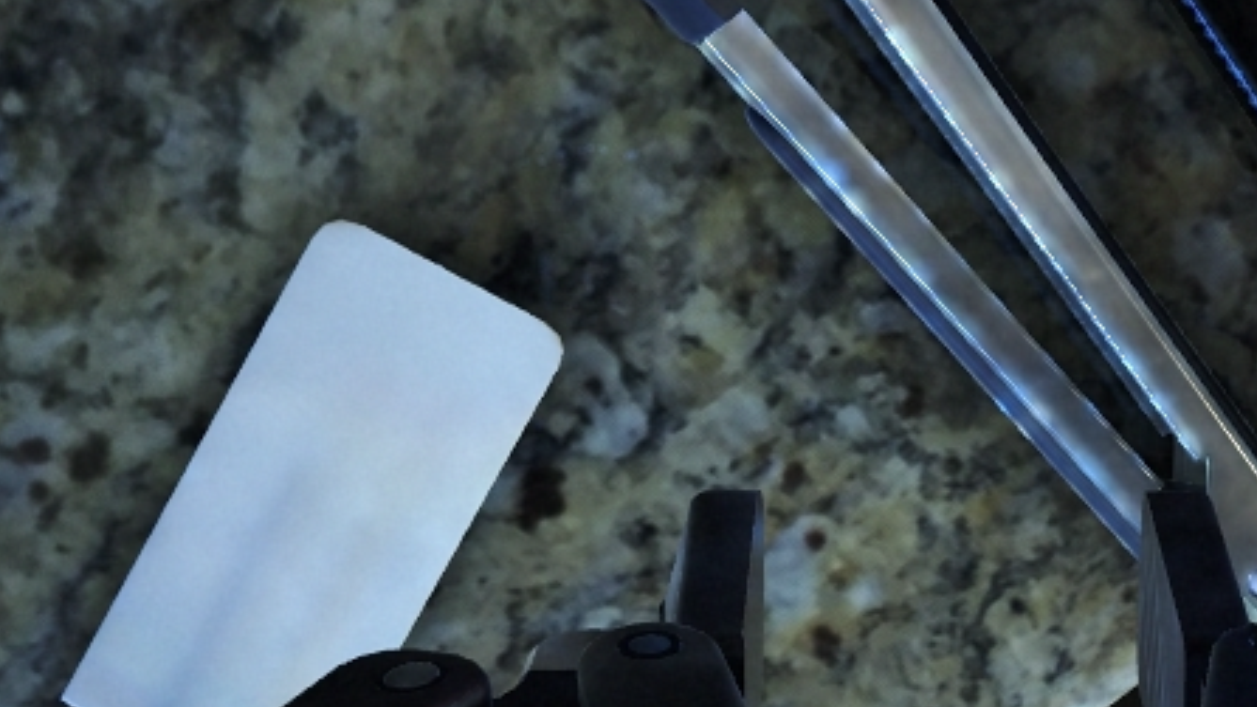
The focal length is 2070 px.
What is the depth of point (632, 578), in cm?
34.1
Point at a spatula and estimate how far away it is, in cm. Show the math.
Pixel: (398, 443)
Edges: (174, 489), (414, 619)
Apparent size = sqrt((414 - 174)^2 + (619 - 489)^2) = 273 px
Actual size ≈ 4.2 cm
Distance = focal length * actual size / apparent size = 2070 * 4.2 / 273 = 31.8 cm
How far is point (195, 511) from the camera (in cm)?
32.0
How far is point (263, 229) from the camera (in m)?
0.320
